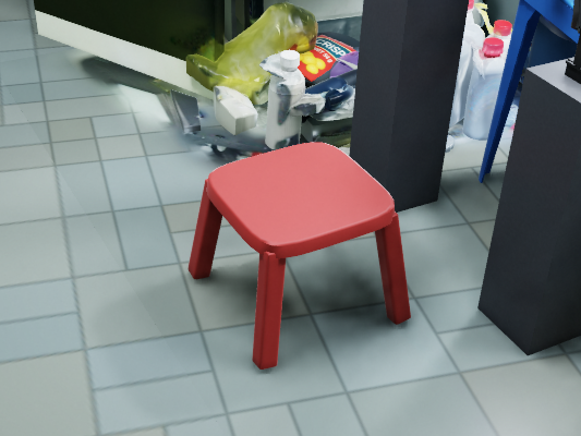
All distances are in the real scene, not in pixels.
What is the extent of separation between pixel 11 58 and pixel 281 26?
2.414ft

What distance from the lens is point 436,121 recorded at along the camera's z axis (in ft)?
6.28

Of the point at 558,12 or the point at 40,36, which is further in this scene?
the point at 40,36

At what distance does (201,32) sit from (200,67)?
0.08m

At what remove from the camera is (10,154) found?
6.971ft

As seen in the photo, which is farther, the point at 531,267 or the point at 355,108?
the point at 355,108

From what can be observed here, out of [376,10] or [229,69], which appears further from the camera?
[229,69]

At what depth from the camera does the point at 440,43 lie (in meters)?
1.81

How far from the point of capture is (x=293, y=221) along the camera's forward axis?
1548 mm

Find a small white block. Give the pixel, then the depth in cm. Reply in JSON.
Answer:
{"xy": [244, 119], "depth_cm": 223.6}

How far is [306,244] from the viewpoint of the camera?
1515mm

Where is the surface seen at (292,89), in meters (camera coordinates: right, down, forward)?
(0.005, -0.278, 2.094)

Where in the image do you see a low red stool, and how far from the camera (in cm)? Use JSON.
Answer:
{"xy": [306, 213], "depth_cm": 156.8}

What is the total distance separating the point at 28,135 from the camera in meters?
2.19

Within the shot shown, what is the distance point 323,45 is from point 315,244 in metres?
1.00

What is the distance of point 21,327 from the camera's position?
1.66 m

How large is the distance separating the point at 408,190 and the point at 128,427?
79.5 cm

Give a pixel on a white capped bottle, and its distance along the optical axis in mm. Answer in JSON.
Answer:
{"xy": [293, 81], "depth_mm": 2090}

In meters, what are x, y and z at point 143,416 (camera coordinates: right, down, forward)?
(-0.230, 0.311, 1.507)

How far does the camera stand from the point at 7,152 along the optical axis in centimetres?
213.1
